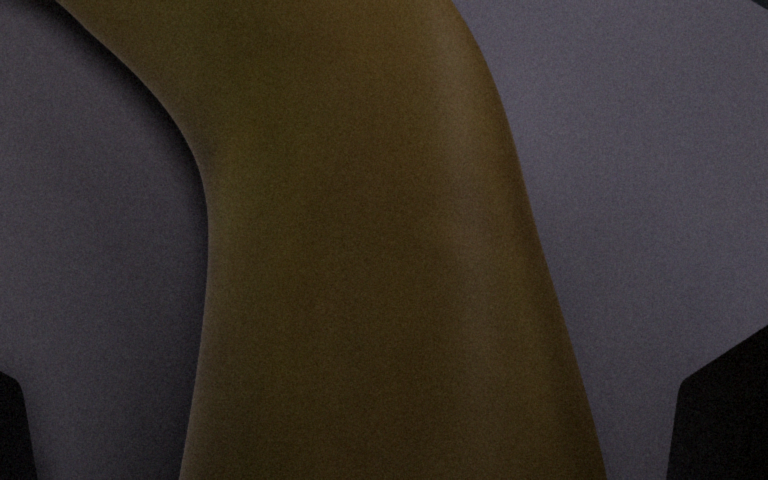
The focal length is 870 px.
Q1. How much must you move, and which ways, to put your fingers on the point at x=413, y=97?
A. right: 6 millimetres, then down: 26 millimetres, then forward: 23 millimetres
B. right: 6 millimetres, then up: 26 millimetres, then forward: 23 millimetres
A1. B

Q2. How far ahead along the tool axis is the point at x=485, y=73 from the TCP?
A. 109 millimetres
B. 208 millimetres
C. 57 millimetres
D. 30 millimetres
A2. D

Q3. Going by the picture from the wrist, should the gripper shift up or shift down to point at the point at x=485, y=73?
A. down
B. up
A3. B

Q4. Left or right: which way must the jaws travel to line up with the point at x=539, y=219?
A. right
B. left
A4. A

